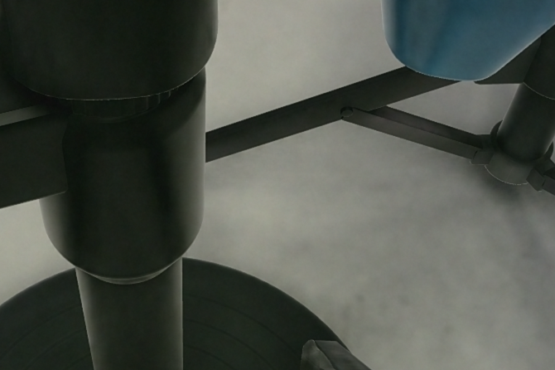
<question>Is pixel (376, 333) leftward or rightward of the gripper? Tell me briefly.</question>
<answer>Right!</answer>
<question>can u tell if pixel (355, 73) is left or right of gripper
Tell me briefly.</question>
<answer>Pixel (355, 73)? right.</answer>
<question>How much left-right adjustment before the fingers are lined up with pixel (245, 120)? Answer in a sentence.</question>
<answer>It comes to 0.9 inches to the right.</answer>
